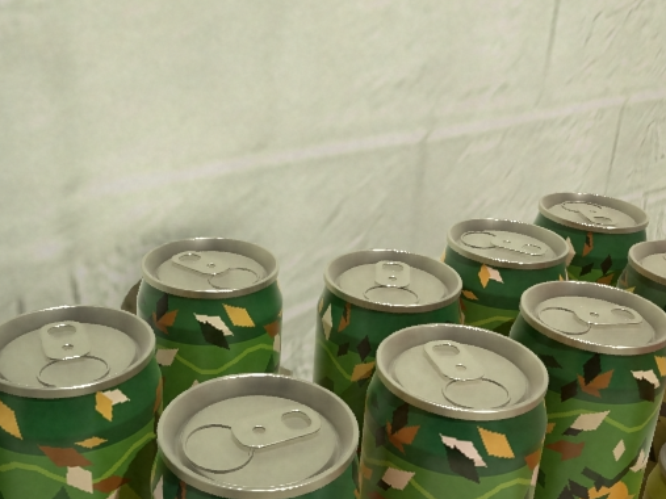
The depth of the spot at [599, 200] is 40 centimetres.
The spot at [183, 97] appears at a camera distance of 30 centimetres.
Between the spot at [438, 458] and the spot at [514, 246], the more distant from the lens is the spot at [514, 246].
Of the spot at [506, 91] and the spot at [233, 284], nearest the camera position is the spot at [233, 284].
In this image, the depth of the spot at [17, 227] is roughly 28 centimetres.
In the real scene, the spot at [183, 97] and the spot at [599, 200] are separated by 21 centimetres, point to point.
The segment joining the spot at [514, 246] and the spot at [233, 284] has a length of 12 centimetres.
